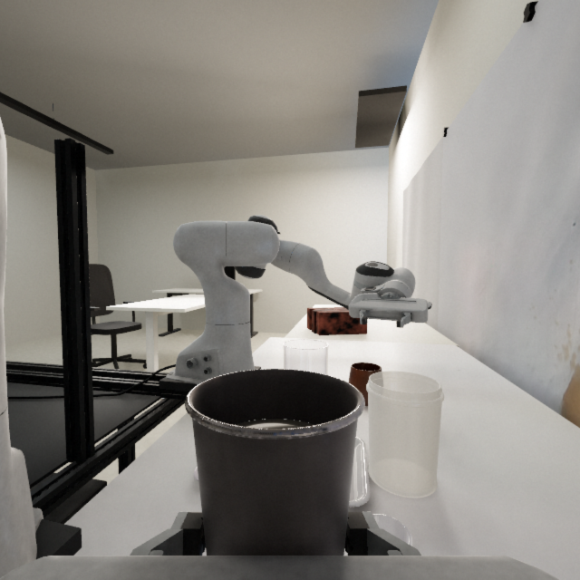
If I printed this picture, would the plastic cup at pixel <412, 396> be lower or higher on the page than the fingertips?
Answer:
higher
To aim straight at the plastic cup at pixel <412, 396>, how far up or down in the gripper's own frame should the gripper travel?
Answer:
1.4 cm up
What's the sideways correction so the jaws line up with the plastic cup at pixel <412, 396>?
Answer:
17.5 cm right
